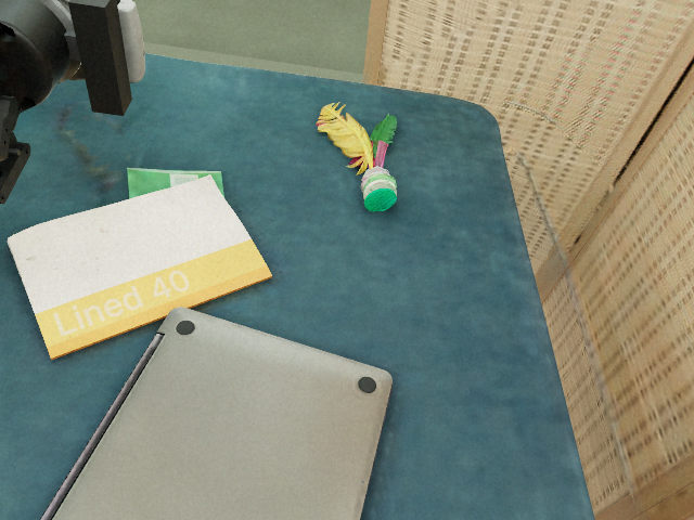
more distant of point (434, 187) / point (383, 378) - Point (434, 187).
greater camera distance (the colourful feather shuttlecock near (359, 143), point (332, 406)) - The colourful feather shuttlecock near (359, 143).
point (20, 364) distance from lens - 18.7 in.
point (38, 299) distance from viewpoint - 19.9 in.
point (639, 181) z distance from camera - 36.2 in.
point (576, 183) depth estimate - 40.2 in.
the colourful feather shuttlecock near (359, 143) distance from point (576, 183) - 19.5 in.
real distance point (639, 181) to point (332, 406) - 27.7 in.
